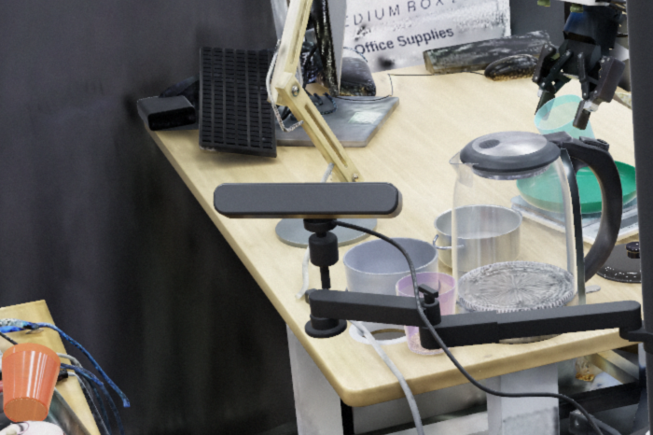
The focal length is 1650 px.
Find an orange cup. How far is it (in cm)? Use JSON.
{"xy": [30, 364], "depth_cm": 207.4}
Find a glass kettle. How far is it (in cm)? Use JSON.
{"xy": [494, 201], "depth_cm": 195.4}
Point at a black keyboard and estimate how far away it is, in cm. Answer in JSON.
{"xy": [233, 124], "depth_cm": 276.8}
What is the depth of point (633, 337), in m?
1.534
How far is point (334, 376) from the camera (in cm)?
198.2
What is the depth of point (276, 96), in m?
2.242
